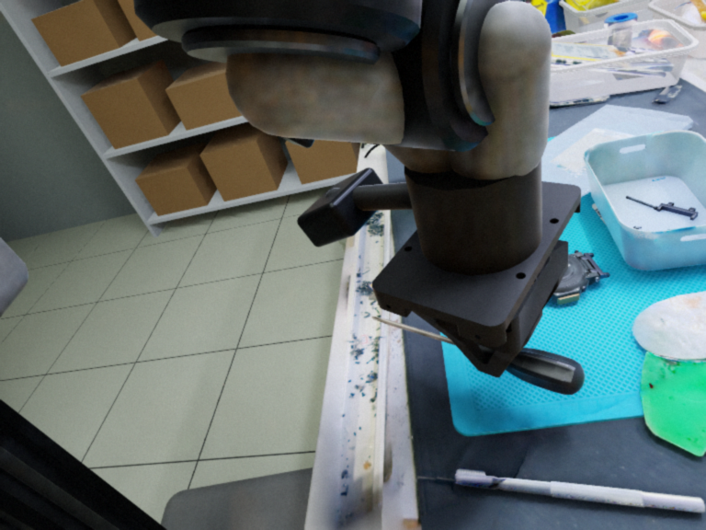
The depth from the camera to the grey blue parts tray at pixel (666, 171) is 408 millimetres.
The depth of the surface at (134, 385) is 1559 millimetres.
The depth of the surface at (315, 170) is 2081 millimetres.
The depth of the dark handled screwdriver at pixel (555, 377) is 249 millimetres.
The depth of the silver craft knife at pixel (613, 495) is 231 millimetres.
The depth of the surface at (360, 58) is 103 millimetres.
